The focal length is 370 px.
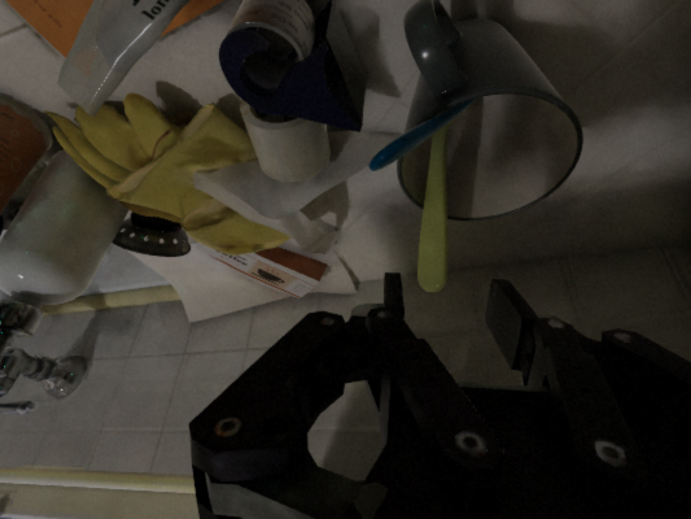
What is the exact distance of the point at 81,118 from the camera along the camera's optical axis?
30.9 cm

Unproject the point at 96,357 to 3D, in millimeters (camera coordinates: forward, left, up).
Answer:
(641, 417, -165)

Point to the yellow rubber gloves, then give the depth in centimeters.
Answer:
(143, 177), 31.5 centimeters

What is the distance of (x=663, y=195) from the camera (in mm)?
356

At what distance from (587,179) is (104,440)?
69.2cm

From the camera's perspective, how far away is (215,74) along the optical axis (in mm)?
283

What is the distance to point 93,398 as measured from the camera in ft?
1.955

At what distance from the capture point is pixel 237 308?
0.575m

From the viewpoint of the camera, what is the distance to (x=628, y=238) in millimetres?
416

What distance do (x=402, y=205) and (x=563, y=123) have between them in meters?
0.204

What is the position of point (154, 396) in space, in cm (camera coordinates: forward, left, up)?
(55.6, 27.8, -20.0)

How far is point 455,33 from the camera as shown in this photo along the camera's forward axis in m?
0.211

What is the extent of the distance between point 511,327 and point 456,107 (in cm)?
11.9

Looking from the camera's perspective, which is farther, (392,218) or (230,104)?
(392,218)

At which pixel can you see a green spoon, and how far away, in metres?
(437, 254), 0.225 metres

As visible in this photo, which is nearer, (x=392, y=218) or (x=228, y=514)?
(x=228, y=514)

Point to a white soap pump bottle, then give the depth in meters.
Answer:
(55,217), 0.314 meters

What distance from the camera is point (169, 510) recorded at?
524mm

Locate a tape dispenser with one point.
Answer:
[265, 82]

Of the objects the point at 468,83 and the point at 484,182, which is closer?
the point at 468,83

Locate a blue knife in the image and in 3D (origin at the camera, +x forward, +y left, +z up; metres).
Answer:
(427, 131), at (0.162, -0.036, 0.056)

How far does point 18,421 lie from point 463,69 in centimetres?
81.4
